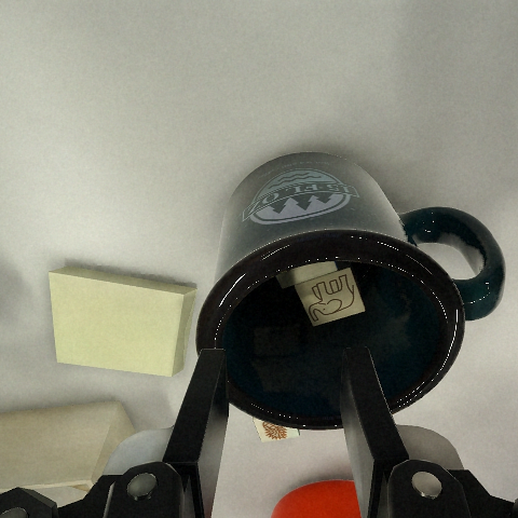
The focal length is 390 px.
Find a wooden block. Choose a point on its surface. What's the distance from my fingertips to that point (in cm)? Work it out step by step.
Where the fingertips would meet: at (285, 376), depth ~ 11.1 cm
Wooden block: at (315, 294), depth ~ 19.3 cm
Ahead = object depth - fingertip depth = 19.3 - 11.1 = 8.2 cm
Right of the fingertips ~ 1.6 cm
Down from the fingertips ~ -1.6 cm
Distance = sqrt(ahead**2 + right**2 + down**2) = sqrt(8.2**2 + 1.6**2 + (-1.6)**2) = 8.5 cm
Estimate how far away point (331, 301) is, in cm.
19.6
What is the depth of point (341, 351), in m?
0.202
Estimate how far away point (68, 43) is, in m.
0.168
